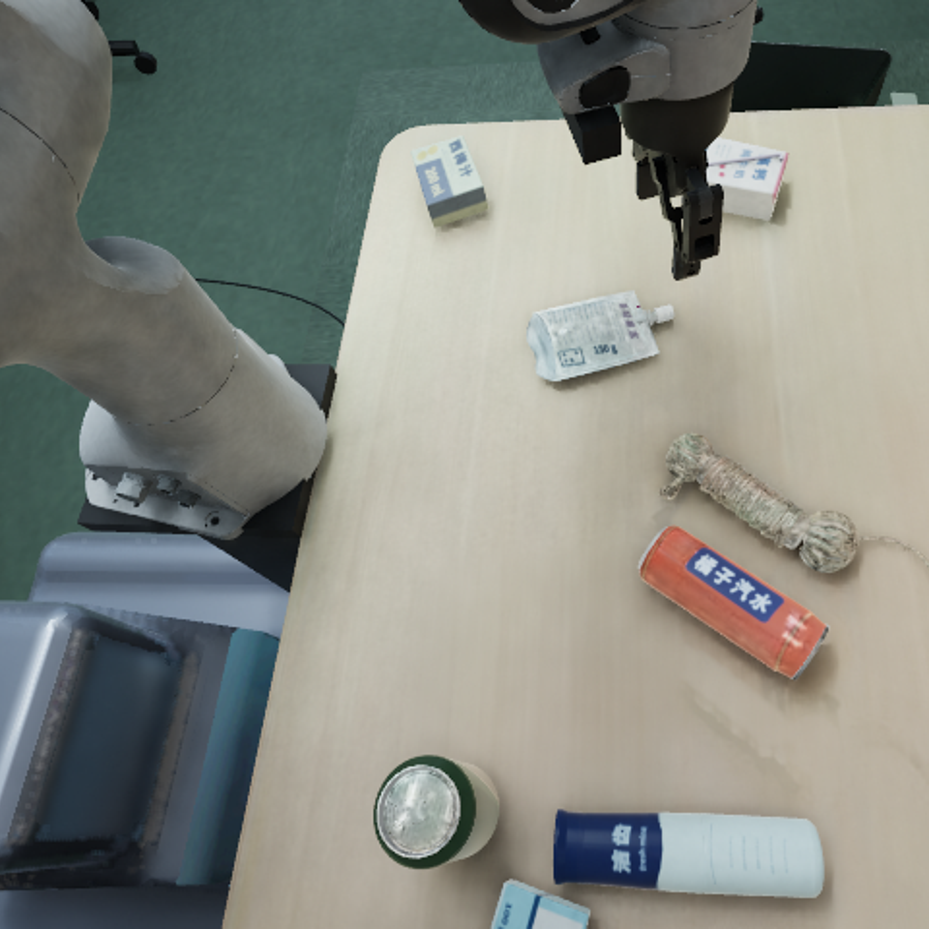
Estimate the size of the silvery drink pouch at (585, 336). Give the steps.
Real size ≈ 12.6 cm
Endpoints: (532, 350), (657, 318)
Apparent size = sqrt((657 - 532)^2 + (350 - 318)^2) = 129 px
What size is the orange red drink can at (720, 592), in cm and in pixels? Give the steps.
Real size ≈ 14.4 cm
Endpoints: (648, 544), (814, 655)
Apparent size = sqrt((814 - 648)^2 + (655 - 544)^2) = 200 px
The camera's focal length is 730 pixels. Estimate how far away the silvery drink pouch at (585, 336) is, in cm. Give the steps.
Depth = focal length * real size / apparent size = 730 * 12.6 / 129 = 71.3 cm
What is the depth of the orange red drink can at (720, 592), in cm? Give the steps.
Depth = focal length * real size / apparent size = 730 * 14.4 / 200 = 52.6 cm
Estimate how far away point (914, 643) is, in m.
0.573
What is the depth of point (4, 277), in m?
0.349
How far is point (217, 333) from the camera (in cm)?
52.9
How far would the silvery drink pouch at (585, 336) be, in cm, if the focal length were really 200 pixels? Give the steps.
Depth = focal length * real size / apparent size = 200 * 12.6 / 129 = 19.5 cm
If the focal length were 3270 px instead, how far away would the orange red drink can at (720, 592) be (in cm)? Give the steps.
Depth = focal length * real size / apparent size = 3270 * 14.4 / 200 = 235.4 cm
